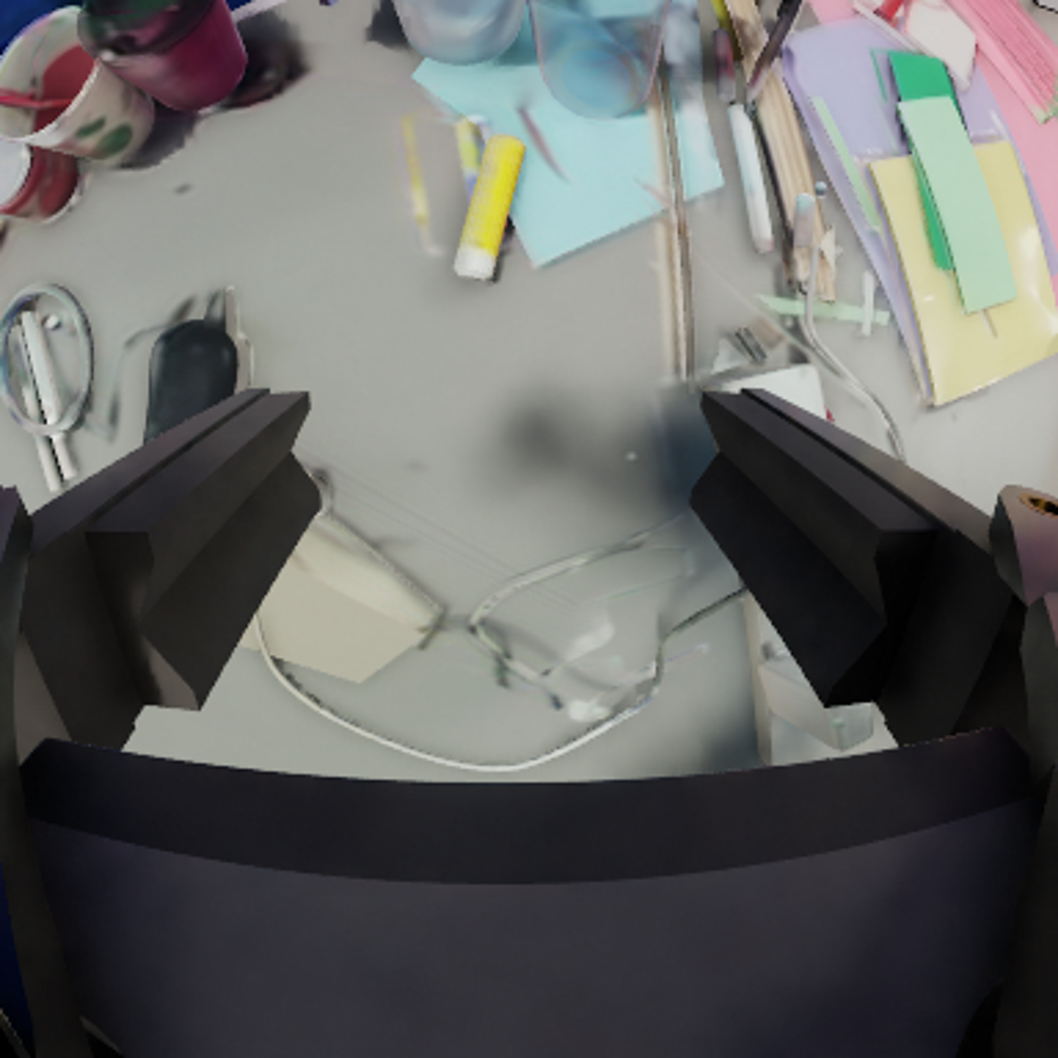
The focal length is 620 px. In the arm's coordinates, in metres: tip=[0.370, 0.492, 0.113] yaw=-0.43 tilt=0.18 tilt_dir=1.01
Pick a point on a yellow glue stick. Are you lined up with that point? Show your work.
Yellow glue stick: pixel (502, 147)
Where the gripper would land: (486, 393)
Error right in the image: about 0.008 m
Error up in the image: about 0.119 m
Image right, in the arm's axes = (cos(yaw), sin(yaw)) = (cos(-0.43), sin(-0.43)) = (0.909, -0.417)
Image up, in the arm's axes = (-sin(yaw), cos(yaw)) = (0.417, 0.909)
Move = error right * image right + error up * image up = 0.008 * (0.909, -0.417) + 0.119 * (0.417, 0.909) = (0.057, 0.105) m
Goal = tip + move = (0.370, 0.492) + (0.057, 0.105) = (0.427, 0.597) m
Distance to move = sqrt(0.057^2 + 0.105^2) = 0.119 m
Lined up (within 0.02 m)? 0.119 >= 0.02, so no
